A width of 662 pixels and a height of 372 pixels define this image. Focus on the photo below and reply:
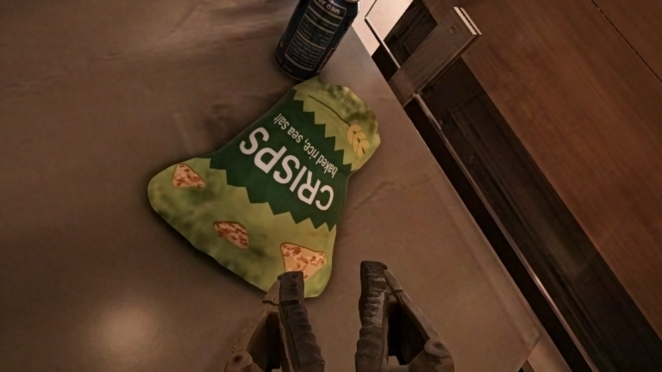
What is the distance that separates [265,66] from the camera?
0.40m

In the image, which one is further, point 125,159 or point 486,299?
point 486,299

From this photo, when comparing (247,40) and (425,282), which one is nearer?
(425,282)

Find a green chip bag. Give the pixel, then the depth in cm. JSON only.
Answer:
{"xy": [297, 205], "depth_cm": 27.3}

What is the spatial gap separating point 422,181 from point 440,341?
0.35 meters

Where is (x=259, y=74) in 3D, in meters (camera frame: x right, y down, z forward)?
(-0.088, -0.136, 0.387)

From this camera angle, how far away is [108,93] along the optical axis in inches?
11.38

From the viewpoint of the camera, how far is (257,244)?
26.4 cm

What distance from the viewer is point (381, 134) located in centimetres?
44.6

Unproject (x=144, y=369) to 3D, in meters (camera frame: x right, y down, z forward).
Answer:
(-0.128, 0.126, 0.217)

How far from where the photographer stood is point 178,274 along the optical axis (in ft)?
0.83

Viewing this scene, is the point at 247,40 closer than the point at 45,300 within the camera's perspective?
No

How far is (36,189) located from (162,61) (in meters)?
0.17

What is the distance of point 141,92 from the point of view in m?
0.30

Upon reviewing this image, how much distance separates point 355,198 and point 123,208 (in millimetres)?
228

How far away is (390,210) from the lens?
389 millimetres

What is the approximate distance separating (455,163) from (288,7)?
69.4 cm

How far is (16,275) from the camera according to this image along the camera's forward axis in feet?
0.68
